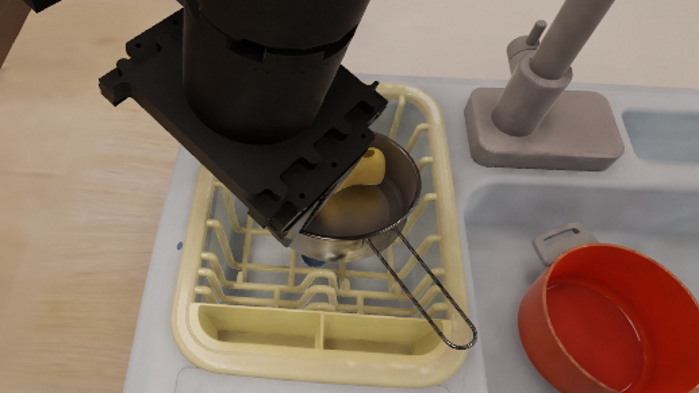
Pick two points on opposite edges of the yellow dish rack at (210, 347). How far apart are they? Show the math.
True size ≈ 13.2 cm
Edges: (181, 255), (416, 388)
Apparent size = sqrt((416 - 181)^2 + (388 - 255)^2) = 270 px
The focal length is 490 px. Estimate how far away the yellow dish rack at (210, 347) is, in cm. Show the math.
Depth = focal length * true size / apparent size = 490 * 13.2 / 270 = 24.0 cm
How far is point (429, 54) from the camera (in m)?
0.492
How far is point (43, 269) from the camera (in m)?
0.354
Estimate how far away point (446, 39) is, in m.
0.503
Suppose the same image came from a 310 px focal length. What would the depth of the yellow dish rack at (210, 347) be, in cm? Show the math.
Depth = focal length * true size / apparent size = 310 * 13.2 / 270 = 15.2 cm
